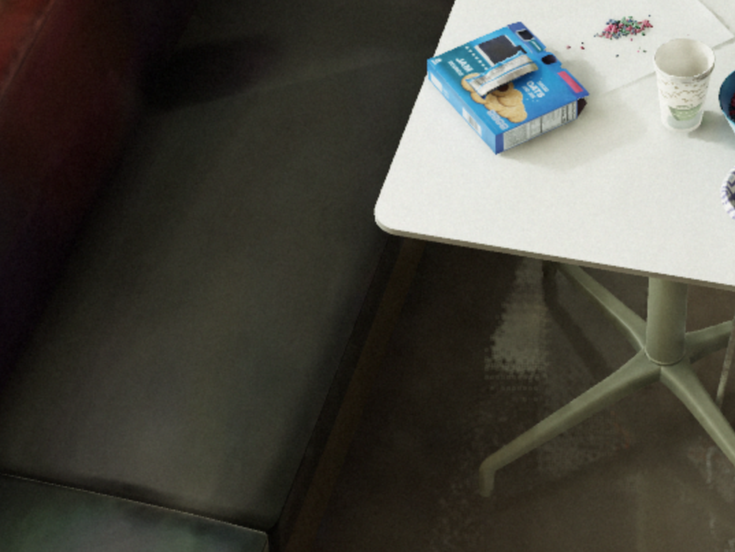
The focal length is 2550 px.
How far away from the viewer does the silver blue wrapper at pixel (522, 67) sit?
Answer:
Roughly 12.6 ft from the viewpoint.
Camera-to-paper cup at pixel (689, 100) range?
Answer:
Maybe 12.3 ft.
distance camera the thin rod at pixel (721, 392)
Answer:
13.9 ft from the camera.
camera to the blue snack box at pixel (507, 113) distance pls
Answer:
About 12.4 ft.
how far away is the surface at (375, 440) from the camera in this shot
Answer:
Looks like 14.4 ft.
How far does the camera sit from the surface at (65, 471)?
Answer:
Roughly 12.3 ft from the viewpoint.
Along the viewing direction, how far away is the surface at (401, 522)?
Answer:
Around 14.0 ft.
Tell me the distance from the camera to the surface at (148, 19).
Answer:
That's 14.0 ft.
